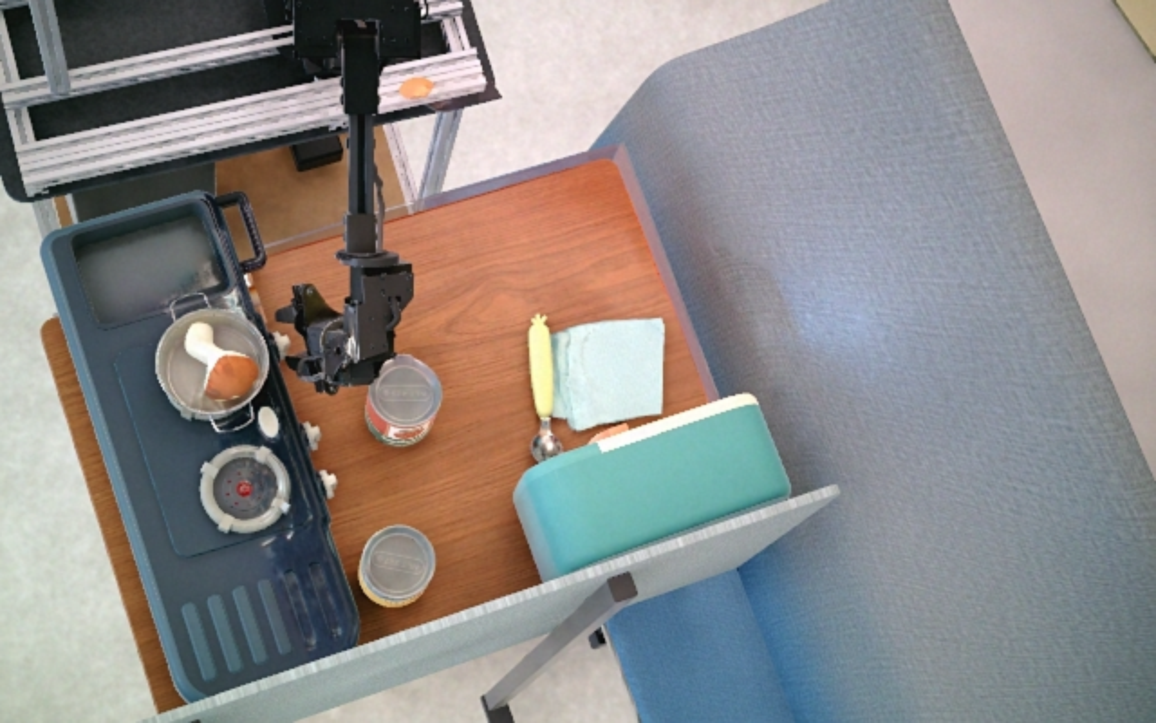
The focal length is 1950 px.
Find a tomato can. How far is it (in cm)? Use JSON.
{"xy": [400, 380], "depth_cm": 177.7}
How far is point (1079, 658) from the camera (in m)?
1.78
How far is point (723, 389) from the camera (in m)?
2.01
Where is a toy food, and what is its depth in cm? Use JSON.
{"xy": [228, 366], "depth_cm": 172.0}
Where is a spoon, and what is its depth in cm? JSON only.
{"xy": [540, 447], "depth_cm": 185.1}
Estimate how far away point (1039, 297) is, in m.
1.81
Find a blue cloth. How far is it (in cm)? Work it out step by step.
Pixel: (605, 376)
Edges: (552, 376), (662, 373)
Size in pixels = √((662 - 552)² + (376 - 373)²) = 110 px
Real size ≈ 10.8 cm
Distance from the camera = focal length · real size / size in pixels = 1950 · 10.8 / 110 = 191.5 cm
